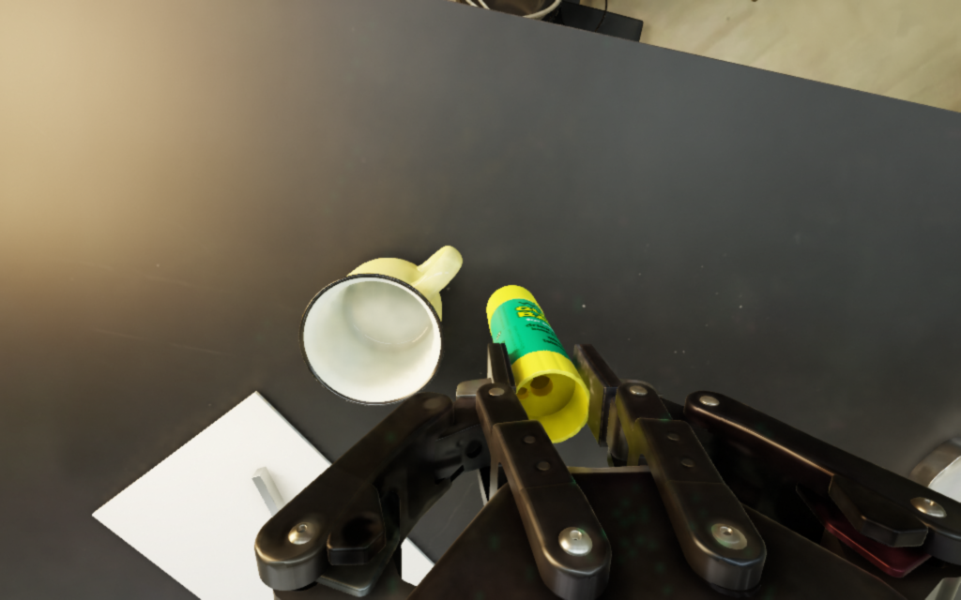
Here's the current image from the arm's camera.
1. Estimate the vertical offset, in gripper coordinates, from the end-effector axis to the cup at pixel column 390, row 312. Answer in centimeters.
4.0 down
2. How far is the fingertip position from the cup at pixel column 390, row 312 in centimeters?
21.6
